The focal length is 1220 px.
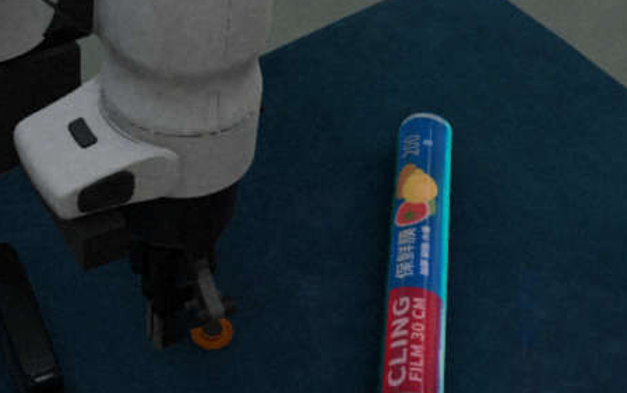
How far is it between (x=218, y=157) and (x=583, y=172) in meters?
0.496

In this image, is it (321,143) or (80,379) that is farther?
(321,143)

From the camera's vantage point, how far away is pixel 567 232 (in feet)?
3.311

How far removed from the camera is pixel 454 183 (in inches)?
40.65

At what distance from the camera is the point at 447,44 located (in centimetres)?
116.3

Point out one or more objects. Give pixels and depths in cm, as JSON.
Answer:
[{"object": "black stapler", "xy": [18, 311], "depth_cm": 82.8}]

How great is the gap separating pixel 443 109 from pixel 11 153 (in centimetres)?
40.0

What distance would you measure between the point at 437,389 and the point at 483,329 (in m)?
0.105

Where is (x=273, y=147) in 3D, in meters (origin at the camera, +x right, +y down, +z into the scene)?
(-0.034, -0.042, 1.035)

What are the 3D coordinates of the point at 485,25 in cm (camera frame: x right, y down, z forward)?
(16.9, -16.8, 119.0)

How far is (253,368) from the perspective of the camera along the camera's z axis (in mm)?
878

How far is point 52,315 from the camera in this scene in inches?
34.99

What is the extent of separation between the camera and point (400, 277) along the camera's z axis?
0.902 m

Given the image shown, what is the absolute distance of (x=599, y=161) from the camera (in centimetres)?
107.5

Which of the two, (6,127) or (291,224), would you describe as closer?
(291,224)

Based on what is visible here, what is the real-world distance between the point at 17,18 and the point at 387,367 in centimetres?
44.8

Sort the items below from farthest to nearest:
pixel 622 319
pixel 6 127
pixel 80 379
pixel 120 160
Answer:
pixel 6 127 > pixel 622 319 > pixel 80 379 > pixel 120 160

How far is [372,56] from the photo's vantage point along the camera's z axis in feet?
3.725
